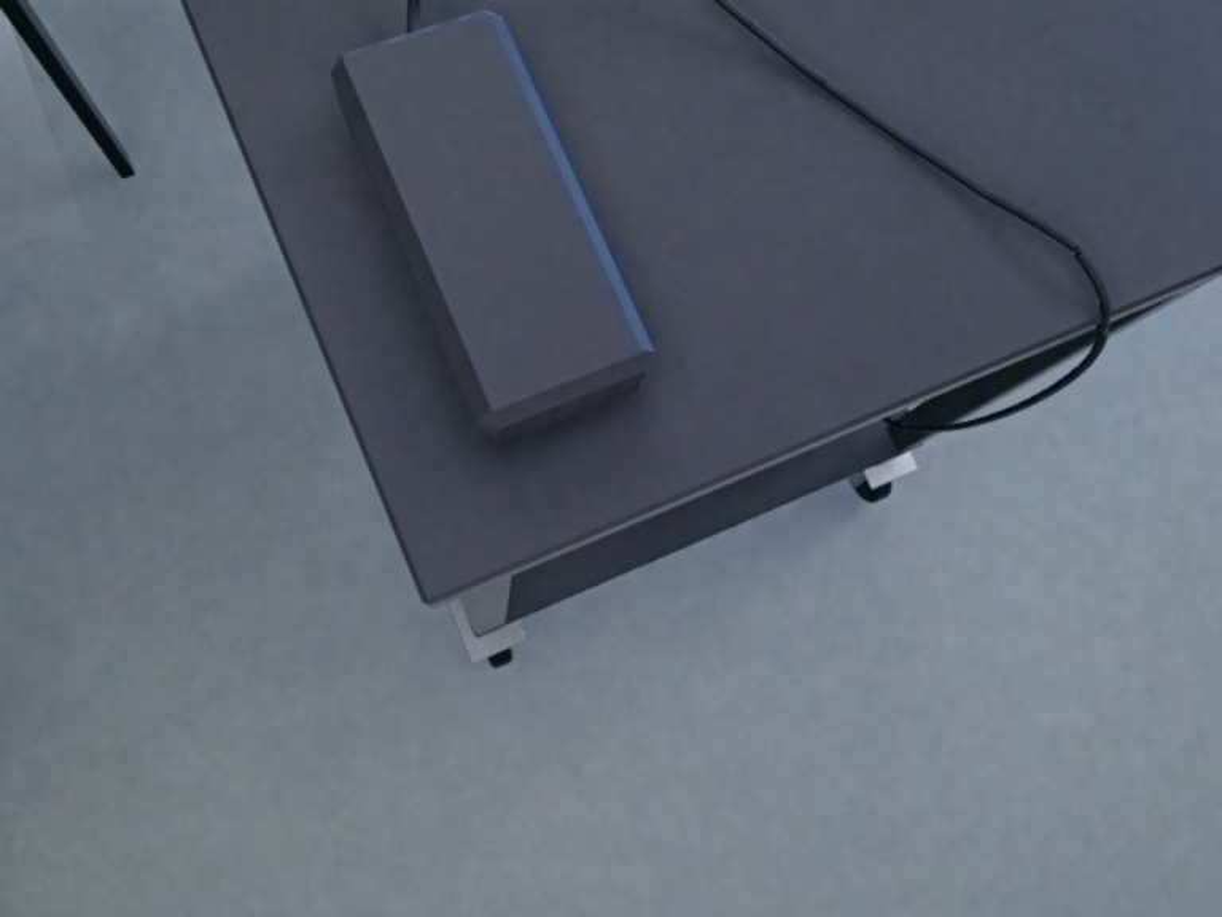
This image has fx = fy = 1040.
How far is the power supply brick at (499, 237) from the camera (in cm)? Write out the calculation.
True size ≈ 14.1 cm
Edges: (413, 31), (575, 415)
Size in pixels = sqrt((575 - 413)^2 + (415 - 31)^2) = 417 px
Distance from the camera = focal length * true size / size in pixels = 1040 * 14.1 / 417 = 35.2 cm
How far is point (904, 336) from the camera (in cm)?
38.4
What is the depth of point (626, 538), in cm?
92.3
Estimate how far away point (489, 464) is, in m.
0.36
